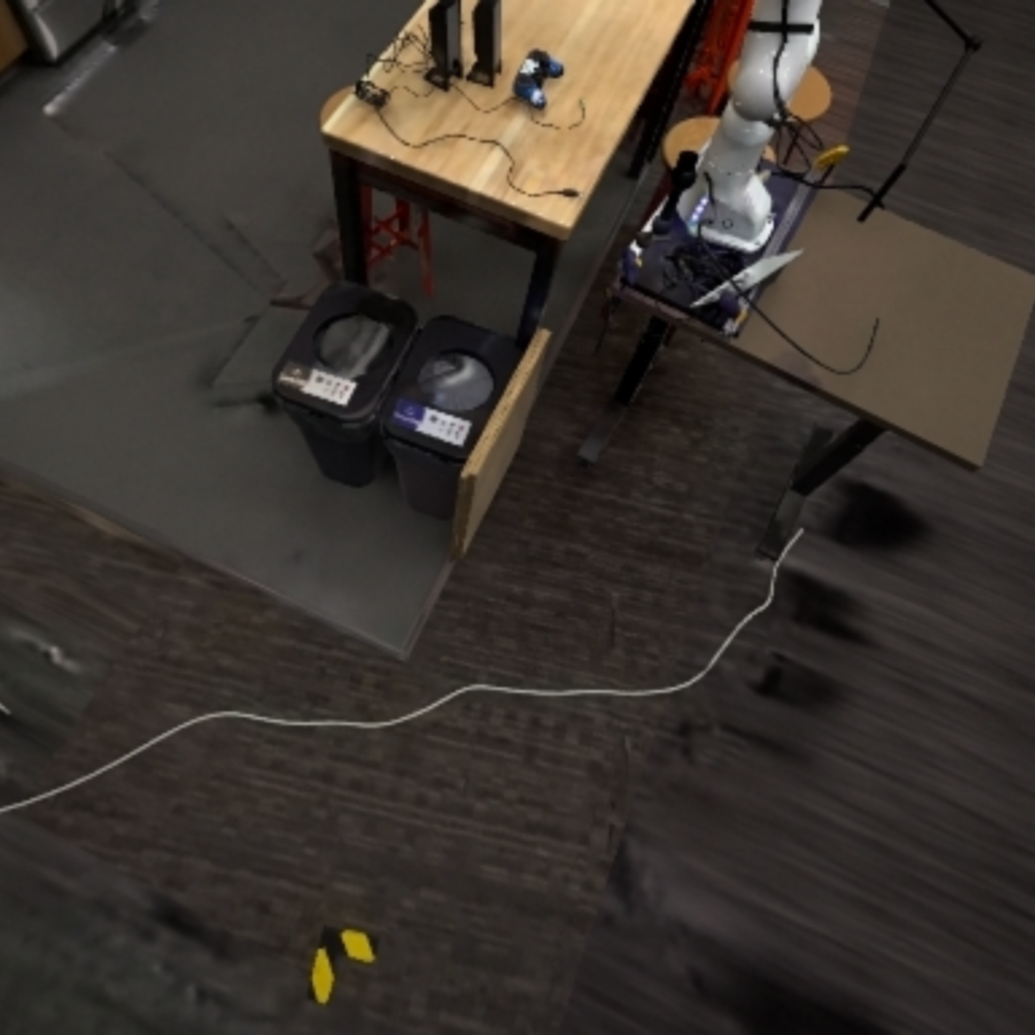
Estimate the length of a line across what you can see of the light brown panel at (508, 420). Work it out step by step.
Physical size ≈ 57.8 cm
Edge pixels: (452, 533), (549, 339)
Size in the image = √((549 - 452)² + (533 - 339)²) = 217 px
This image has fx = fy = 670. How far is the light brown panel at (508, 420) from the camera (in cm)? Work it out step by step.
Depth = focal length × physical size / size in the image = 670 × 57.8 / 217 = 178.5 cm
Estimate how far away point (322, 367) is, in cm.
176.6
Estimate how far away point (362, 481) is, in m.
2.154
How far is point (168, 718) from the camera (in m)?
1.884
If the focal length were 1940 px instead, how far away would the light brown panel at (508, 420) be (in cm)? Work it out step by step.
Depth = focal length × physical size / size in the image = 1940 × 57.8 / 217 = 516.7 cm
